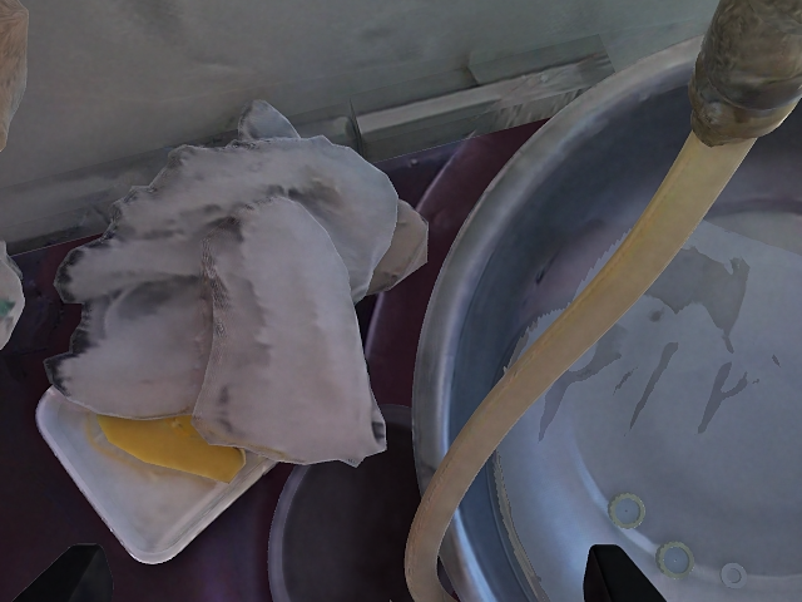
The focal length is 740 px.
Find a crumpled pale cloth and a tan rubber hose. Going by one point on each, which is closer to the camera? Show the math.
Crumpled pale cloth: at (265, 255), depth: about 35.8 cm
Tan rubber hose: at (453, 480), depth: about 31.0 cm
Compare the depths: 31.0 < 35.8
Answer: tan rubber hose
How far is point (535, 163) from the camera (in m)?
0.34
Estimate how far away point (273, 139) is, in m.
0.39
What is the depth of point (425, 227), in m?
0.39
